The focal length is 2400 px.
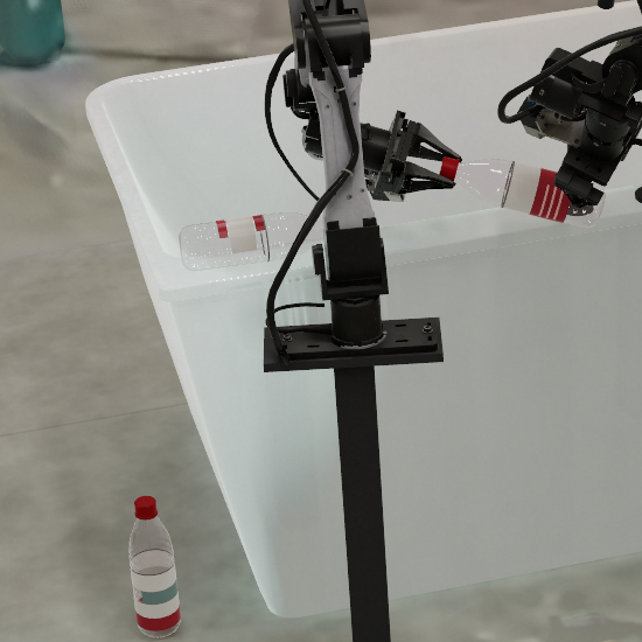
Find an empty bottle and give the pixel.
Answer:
(274, 244)

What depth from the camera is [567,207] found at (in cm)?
316.8

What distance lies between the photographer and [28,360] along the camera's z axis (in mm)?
4208

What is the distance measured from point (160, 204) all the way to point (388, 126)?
40.3cm

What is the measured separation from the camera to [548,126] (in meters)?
3.079

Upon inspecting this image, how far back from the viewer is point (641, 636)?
3.387 meters

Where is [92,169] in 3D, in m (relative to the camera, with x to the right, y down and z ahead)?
(-0.466, -0.309, 4.896)

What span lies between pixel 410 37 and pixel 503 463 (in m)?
0.815

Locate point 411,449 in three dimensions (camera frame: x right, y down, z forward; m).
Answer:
(0.128, 0.182, 3.388)

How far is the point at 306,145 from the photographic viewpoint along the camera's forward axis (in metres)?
3.170

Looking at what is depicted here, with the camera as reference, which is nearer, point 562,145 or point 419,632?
point 419,632

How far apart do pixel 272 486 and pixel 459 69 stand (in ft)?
2.962

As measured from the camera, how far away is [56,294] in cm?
442.0

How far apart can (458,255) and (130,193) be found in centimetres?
50.4

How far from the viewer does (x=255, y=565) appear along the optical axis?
3.440m

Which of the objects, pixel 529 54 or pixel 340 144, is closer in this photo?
pixel 340 144

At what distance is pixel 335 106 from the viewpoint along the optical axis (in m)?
2.919

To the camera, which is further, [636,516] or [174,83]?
[174,83]
